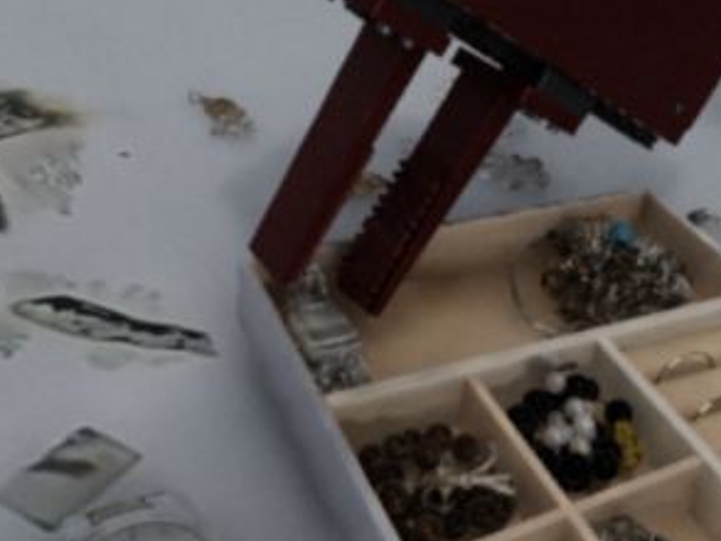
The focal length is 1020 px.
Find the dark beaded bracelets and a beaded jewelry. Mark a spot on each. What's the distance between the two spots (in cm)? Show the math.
Dark beaded bracelets: at (424, 451), depth: about 25.0 cm
Beaded jewelry: at (574, 456), depth: about 25.2 cm
Difference across the image: about 3.7 cm
Depth difference = 25.2 - 25.0 = 0.2 cm
Distance = sqrt(difference across the image^2 + depth difference^2) = sqrt(3.7^2 + 0.2^2) = 3.7 cm
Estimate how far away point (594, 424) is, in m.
0.261
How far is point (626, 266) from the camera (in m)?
0.334
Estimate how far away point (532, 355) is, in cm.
27.8
